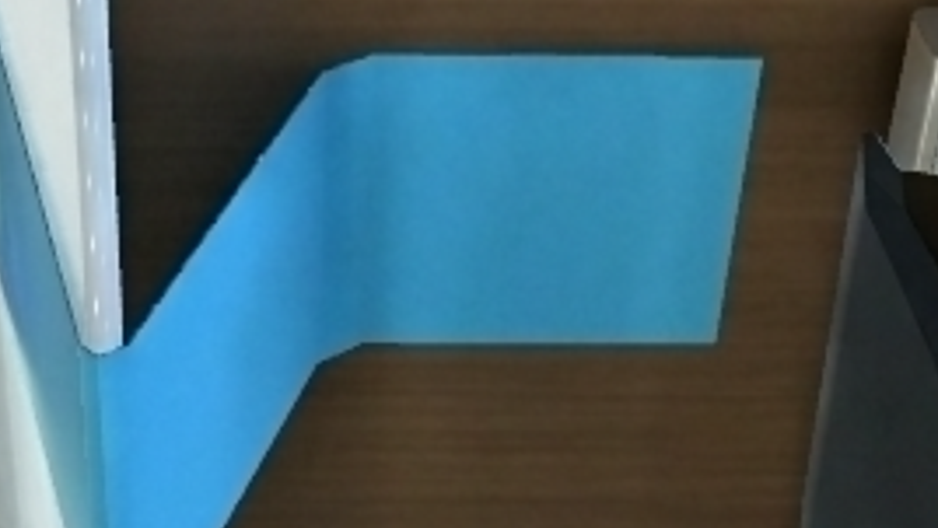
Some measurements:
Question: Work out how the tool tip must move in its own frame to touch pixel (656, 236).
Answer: Right by 2.6 cm, then down by 4.0 cm, then forward by 6.1 cm

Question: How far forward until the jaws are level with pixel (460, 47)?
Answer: 6.1 cm

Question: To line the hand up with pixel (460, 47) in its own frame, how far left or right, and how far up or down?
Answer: Right by 0.9 cm, then down by 2.1 cm

